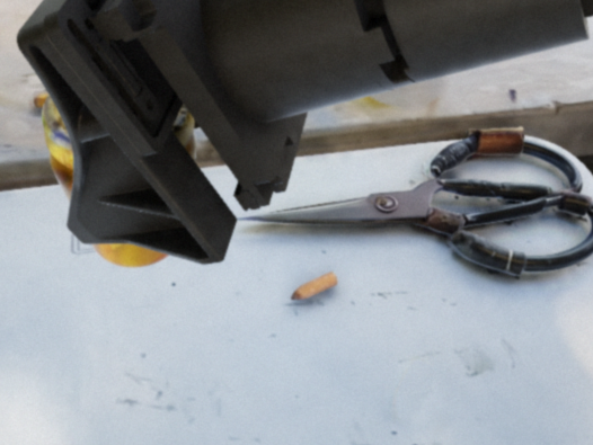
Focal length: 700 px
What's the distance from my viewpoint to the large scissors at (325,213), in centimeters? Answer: About 43.0 centimetres
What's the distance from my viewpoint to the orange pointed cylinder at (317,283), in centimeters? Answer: About 40.0 centimetres
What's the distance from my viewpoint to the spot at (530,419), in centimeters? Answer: About 36.2 centimetres
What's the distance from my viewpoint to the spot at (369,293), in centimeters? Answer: About 40.6 centimetres
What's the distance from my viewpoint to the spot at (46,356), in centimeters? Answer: About 37.3 centimetres
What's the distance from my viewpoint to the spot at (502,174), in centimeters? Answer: About 47.1 centimetres
